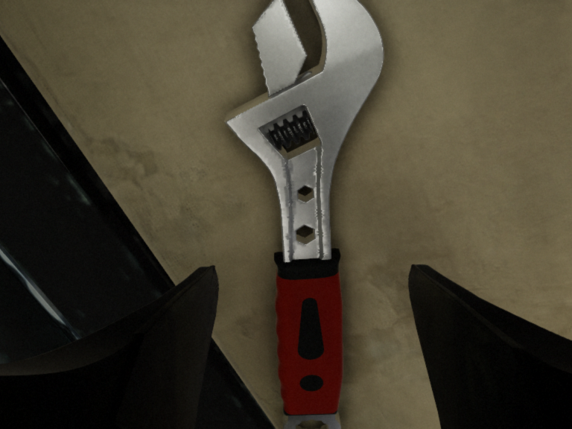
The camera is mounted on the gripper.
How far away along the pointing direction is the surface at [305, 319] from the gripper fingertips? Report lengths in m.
Approximately 0.009 metres
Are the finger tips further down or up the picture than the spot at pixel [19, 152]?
Down
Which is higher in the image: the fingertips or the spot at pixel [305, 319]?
The fingertips
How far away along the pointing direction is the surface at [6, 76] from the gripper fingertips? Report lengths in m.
Approximately 0.082 metres
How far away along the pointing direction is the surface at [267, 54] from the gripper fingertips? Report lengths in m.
Approximately 0.066 metres
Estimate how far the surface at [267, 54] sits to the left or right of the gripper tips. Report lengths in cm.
Left: 1.9 centimetres
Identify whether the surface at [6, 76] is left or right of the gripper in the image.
Left
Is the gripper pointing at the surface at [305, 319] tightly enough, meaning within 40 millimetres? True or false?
False
